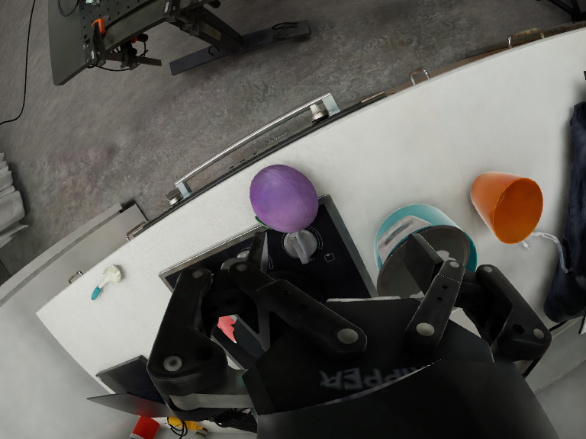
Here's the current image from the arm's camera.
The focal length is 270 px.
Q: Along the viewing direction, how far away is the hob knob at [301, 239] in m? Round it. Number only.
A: 0.33
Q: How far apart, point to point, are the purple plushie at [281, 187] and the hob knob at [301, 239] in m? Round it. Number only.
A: 0.09
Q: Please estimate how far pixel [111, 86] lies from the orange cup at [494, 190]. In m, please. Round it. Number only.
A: 1.64
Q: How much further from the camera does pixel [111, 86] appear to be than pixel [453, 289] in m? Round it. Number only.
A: 1.03
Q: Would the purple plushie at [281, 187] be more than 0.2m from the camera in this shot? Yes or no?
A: yes
